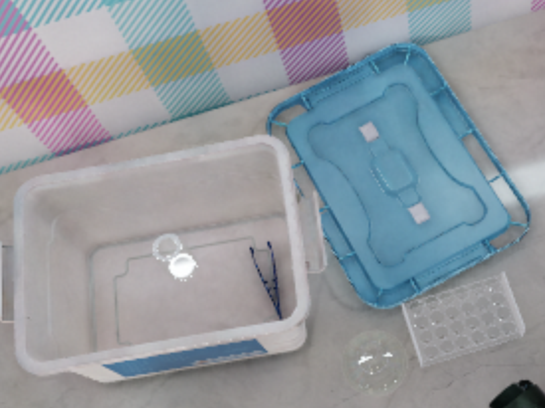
**Estimate how far from the lens the blue storage box lid at (389, 197) is.**
1.192 metres

**Depth estimate for the spot at pixel (24, 343), please.**
1.016 metres

**How far are the spot at pixel (429, 270) and the clear test tube rack at (450, 329) from each other?**
0.090 metres

**What is the depth value of the clear test tube rack at (450, 329)?**
1.082 metres

**How far does the camera sit from the white plastic storage box at (70, 296)?**
1.154 metres

